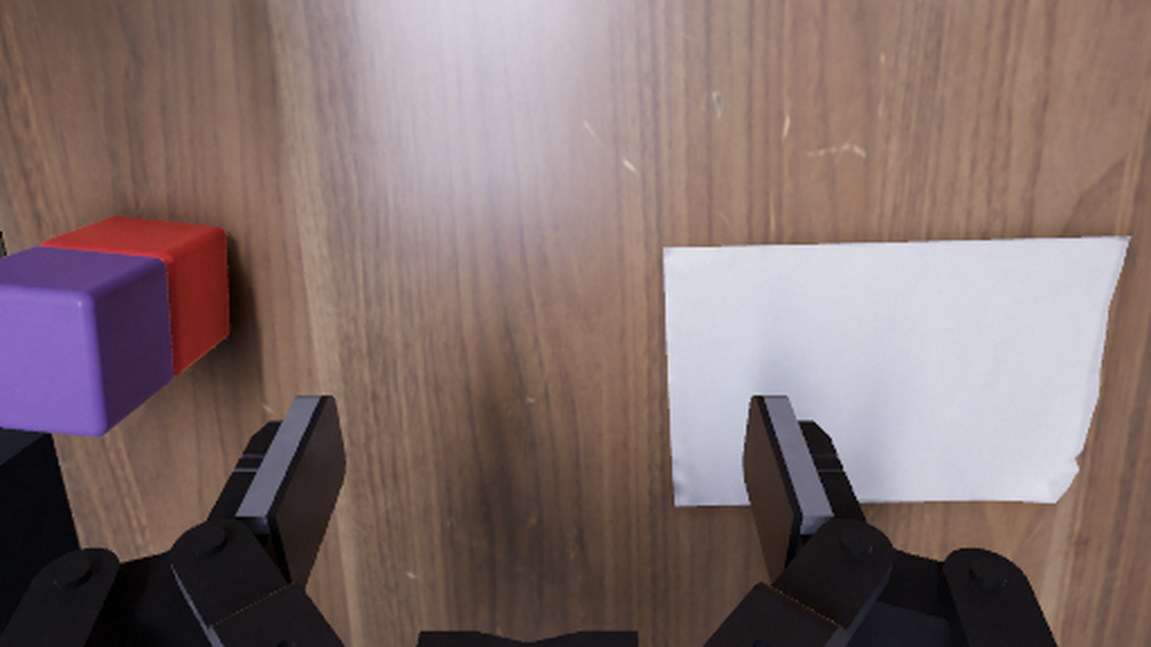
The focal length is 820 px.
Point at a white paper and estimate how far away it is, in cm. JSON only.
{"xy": [958, 317], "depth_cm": 29.1}
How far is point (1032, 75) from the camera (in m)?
0.265
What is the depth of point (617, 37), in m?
0.265
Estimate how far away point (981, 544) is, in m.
0.323
